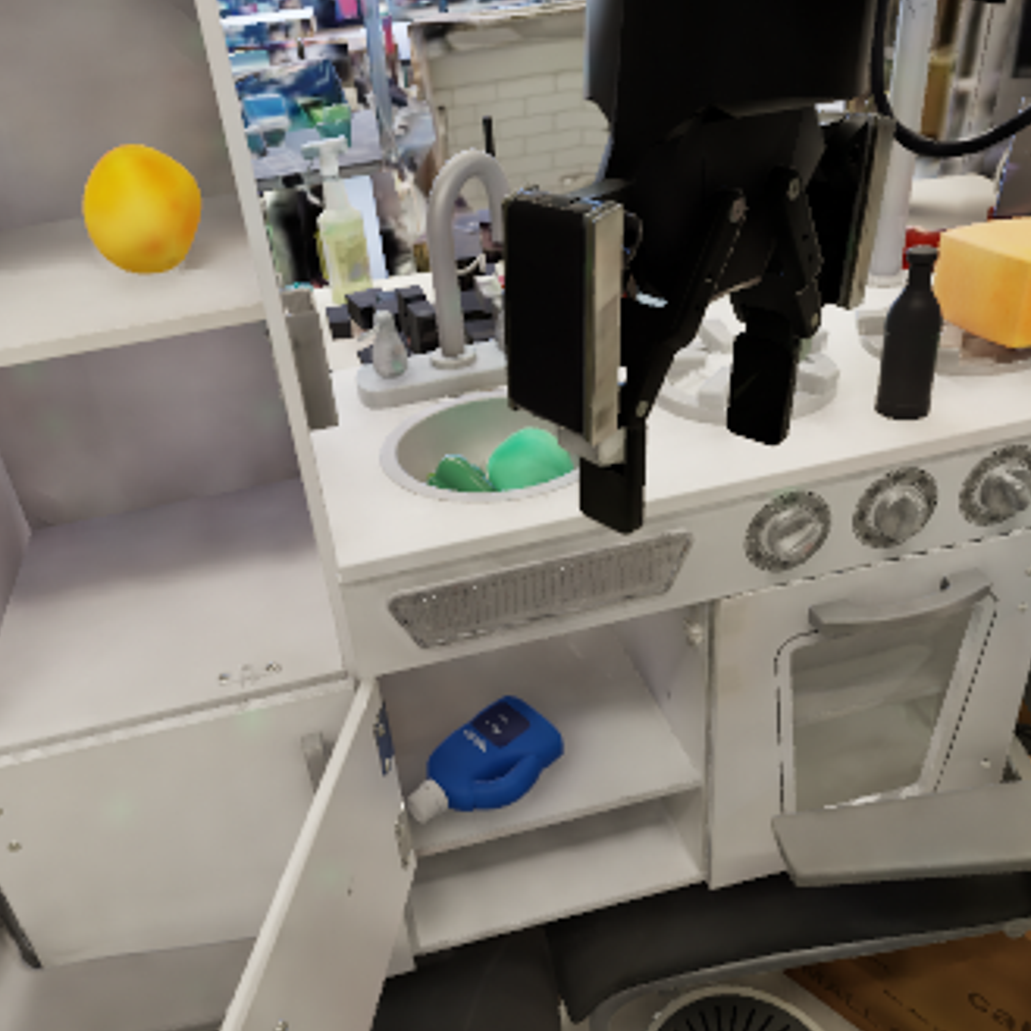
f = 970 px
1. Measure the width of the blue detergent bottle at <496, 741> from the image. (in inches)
3.9in
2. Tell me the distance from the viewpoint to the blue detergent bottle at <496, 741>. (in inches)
29.6in
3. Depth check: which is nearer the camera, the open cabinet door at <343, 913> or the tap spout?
The open cabinet door
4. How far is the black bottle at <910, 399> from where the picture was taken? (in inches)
24.4in
